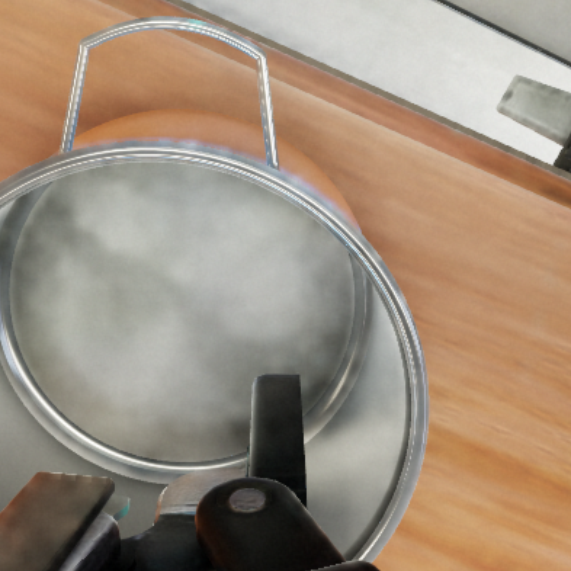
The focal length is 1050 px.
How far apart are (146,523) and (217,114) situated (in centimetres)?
9.3

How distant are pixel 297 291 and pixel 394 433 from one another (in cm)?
5.7

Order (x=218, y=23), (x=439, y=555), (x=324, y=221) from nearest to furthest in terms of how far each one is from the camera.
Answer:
(x=324, y=221)
(x=218, y=23)
(x=439, y=555)

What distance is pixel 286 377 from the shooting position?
16.1 centimetres

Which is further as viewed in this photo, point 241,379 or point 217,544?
point 241,379

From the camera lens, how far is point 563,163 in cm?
33.3

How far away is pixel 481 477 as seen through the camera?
26.5cm

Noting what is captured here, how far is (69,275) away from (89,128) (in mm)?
35

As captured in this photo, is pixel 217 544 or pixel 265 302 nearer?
pixel 217 544

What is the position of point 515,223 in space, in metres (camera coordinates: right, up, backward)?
(0.054, 0.015, -0.245)

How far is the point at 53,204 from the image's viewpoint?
0.238 m

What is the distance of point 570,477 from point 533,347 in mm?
36

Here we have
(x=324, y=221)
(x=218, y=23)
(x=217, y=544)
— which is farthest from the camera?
(x=218, y=23)

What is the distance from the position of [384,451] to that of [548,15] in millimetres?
116

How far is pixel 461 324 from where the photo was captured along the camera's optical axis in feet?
0.829

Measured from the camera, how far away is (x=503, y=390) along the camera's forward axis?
0.847 ft

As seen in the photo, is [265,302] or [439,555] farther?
[439,555]

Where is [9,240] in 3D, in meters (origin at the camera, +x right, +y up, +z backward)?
(-0.064, 0.010, -0.240)

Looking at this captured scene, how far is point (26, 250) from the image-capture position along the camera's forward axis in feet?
0.792

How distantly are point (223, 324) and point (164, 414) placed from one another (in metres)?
0.027

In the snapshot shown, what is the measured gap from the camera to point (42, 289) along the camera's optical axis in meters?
0.244

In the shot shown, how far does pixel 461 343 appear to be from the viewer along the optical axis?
0.254 m

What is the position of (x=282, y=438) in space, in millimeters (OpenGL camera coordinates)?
(0, -21, -142)
